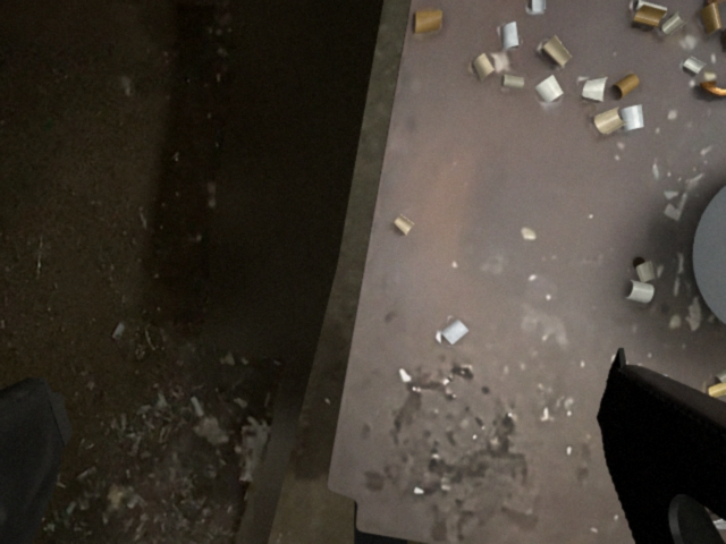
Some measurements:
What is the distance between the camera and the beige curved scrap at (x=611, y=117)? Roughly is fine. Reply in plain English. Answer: About 37 centimeters from the camera.
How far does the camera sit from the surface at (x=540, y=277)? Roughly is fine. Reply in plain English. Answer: About 38 centimeters from the camera.
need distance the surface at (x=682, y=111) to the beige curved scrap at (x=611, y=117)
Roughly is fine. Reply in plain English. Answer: Somewhere around 5 centimeters.
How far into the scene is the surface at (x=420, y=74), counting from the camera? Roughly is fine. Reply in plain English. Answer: The depth is 37 centimeters.
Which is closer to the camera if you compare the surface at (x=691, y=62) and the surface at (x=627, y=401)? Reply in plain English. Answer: The surface at (x=627, y=401) is closest.
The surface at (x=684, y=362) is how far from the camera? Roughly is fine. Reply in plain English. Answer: It's about 38 centimeters away.
